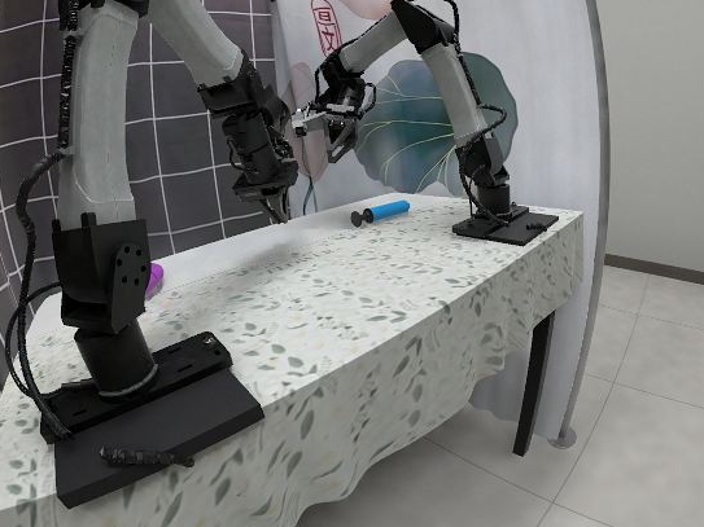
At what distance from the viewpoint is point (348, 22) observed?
87.5 cm

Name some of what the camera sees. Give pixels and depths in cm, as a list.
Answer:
- blue hand pump (375, 216): 73.5 cm

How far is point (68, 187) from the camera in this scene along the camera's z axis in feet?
0.723

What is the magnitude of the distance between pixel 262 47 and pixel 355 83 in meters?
0.265

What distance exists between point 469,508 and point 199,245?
3.153ft

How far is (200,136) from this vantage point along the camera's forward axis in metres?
0.711

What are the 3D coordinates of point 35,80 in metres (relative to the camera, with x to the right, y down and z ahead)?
(-0.632, -0.344, 0.446)

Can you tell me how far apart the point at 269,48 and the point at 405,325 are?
75.6cm

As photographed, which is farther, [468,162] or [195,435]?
[468,162]

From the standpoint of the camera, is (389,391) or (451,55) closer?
(389,391)

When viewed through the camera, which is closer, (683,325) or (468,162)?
(468,162)

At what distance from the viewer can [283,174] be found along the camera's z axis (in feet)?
1.791

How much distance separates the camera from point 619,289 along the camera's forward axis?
5.454 ft

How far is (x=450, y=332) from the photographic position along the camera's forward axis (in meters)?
0.397

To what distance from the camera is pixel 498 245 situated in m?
0.530

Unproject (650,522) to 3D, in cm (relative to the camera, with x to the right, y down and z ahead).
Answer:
(75.9, 69.9, 52.7)

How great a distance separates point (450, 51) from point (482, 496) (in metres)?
1.076

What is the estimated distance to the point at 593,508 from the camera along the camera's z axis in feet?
2.130
